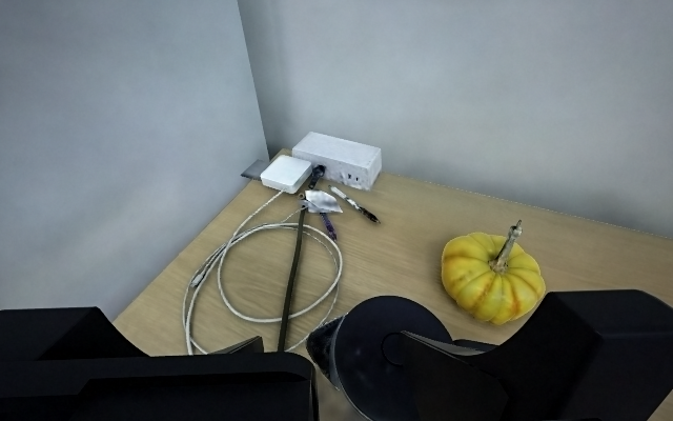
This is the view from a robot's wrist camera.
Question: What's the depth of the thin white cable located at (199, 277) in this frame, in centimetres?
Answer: Approximately 41.4 cm.

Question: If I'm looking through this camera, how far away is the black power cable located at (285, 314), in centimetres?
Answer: Approximately 36.9 cm.

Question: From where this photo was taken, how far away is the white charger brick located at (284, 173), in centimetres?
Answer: Approximately 55.2 cm.

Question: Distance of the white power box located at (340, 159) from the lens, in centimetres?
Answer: Approximately 54.5 cm.

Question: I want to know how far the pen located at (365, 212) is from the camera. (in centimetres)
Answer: Approximately 50.9 cm.

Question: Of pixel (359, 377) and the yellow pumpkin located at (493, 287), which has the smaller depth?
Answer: Pixel (359, 377).

